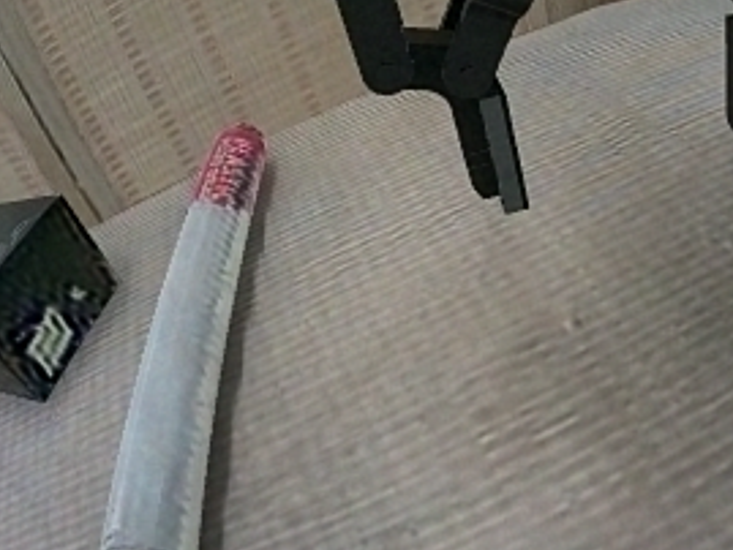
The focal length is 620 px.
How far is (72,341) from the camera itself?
369mm

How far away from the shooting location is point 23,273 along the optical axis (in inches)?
13.25

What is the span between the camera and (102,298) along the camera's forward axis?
0.394 m

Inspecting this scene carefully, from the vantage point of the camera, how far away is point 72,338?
14.55 inches

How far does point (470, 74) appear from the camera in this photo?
135 mm

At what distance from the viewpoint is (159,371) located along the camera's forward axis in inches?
10.51

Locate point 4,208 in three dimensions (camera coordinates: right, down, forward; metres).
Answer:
(-0.260, -0.044, 0.388)

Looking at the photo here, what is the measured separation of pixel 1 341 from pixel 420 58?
306mm

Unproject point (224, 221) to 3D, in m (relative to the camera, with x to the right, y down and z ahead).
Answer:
(-0.083, -0.030, 0.351)

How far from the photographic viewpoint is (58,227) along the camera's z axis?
0.360 meters

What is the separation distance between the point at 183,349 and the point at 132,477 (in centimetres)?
6.9

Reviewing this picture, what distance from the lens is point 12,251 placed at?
0.329 meters

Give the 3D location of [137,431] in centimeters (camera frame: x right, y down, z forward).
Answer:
(-9.9, 6.5, 24.4)

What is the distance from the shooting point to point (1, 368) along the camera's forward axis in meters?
0.332
